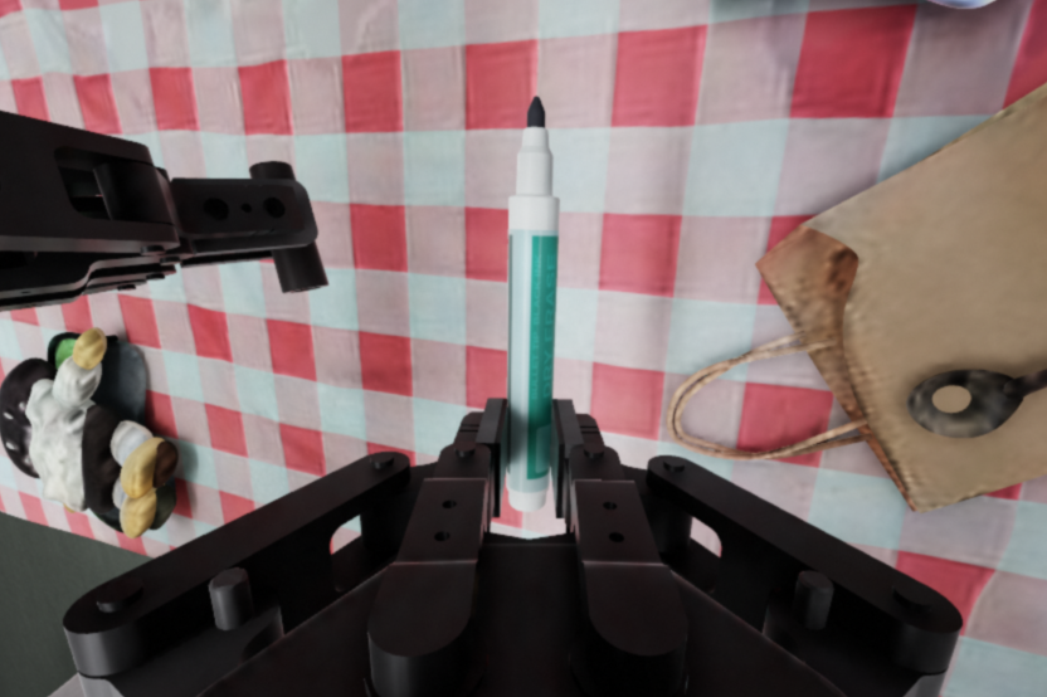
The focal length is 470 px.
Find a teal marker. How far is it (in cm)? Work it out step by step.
Position in the image: (531, 276)
Endpoints: (529, 511), (535, 95)
Size in pixels = √((535 - 529)² + (511 - 95)²) = 416 px
Real size ≈ 12.6 cm
Distance from the camera = focal length · real size / size in pixels = 470 · 12.6 / 416 = 14.2 cm
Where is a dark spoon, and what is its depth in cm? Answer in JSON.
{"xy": [996, 388], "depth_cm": 20.1}
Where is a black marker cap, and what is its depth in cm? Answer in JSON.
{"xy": [292, 267], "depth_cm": 16.8}
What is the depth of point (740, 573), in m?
0.090
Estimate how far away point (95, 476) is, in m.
0.393
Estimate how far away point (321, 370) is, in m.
0.339
